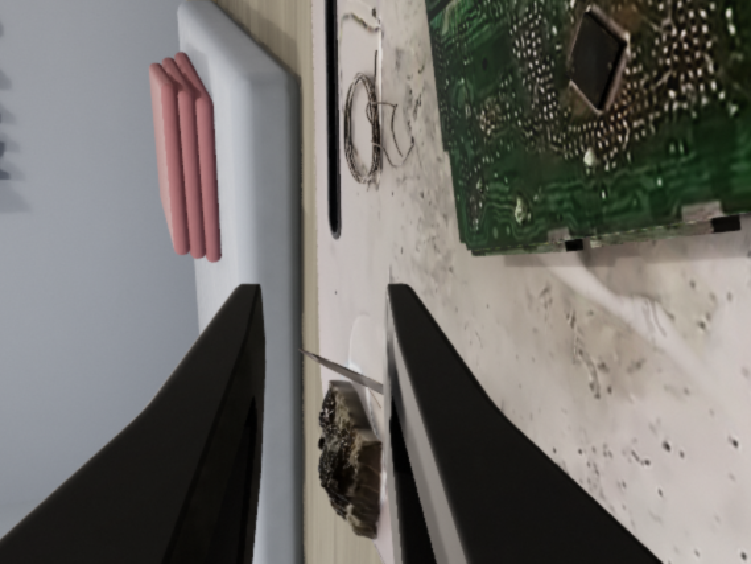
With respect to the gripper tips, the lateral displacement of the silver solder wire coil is 2.1 centimeters to the right.
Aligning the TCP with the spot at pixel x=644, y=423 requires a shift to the right.
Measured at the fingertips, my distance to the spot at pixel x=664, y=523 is 11.2 centimeters.
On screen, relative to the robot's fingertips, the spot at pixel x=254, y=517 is lower.
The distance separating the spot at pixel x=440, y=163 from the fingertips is 17.8 centimeters.
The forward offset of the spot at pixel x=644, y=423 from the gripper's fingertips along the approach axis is 3.3 centimeters.
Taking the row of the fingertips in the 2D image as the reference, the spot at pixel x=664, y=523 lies below it.
